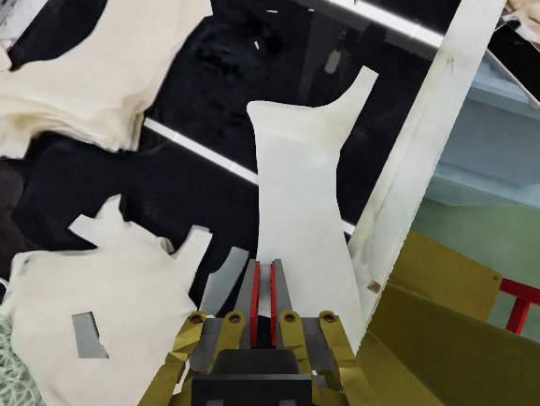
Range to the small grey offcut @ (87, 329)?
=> 7.9 inches.
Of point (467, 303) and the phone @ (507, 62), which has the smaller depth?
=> The phone @ (507, 62).
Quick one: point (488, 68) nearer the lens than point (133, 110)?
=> No.
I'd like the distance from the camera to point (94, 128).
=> 8.6 inches.
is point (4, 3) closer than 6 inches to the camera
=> No.
